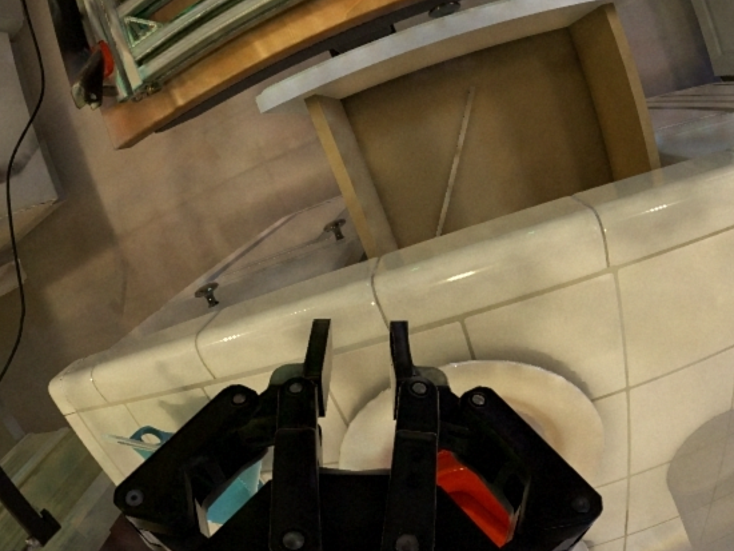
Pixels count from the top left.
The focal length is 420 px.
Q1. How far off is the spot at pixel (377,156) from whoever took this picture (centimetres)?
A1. 43 centimeters

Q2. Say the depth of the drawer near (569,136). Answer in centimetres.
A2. 39 centimeters

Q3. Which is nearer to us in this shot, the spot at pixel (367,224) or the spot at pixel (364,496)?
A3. The spot at pixel (364,496)

